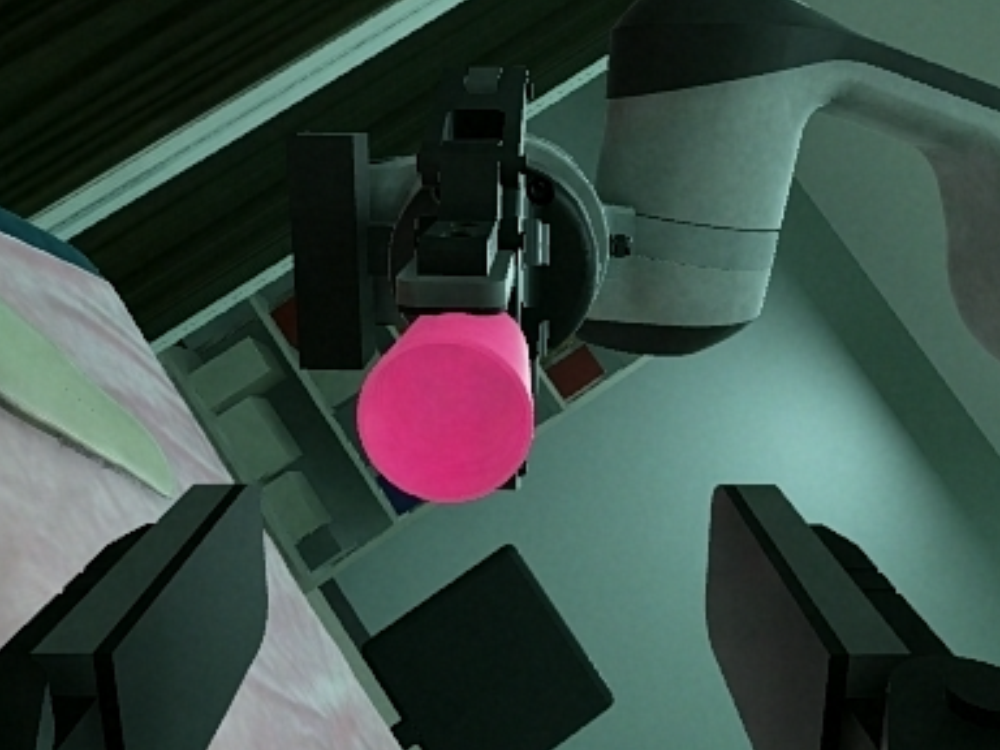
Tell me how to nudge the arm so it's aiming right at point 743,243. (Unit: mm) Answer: Translate 111 millimetres to the right and 5 millimetres up.
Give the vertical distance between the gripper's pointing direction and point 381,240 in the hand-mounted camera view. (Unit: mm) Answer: Point 381,240 is 13 millimetres up.
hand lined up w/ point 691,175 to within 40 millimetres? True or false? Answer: false
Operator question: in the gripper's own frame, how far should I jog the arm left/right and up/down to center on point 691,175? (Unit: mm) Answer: The in-plane displacement from the gripper axis to point 691,175 amounts to 84 millimetres to the right and 36 millimetres up.
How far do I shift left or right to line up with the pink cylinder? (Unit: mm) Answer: Something like 14 millimetres to the left.
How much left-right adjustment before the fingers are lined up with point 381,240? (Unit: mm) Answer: About 49 millimetres to the left.
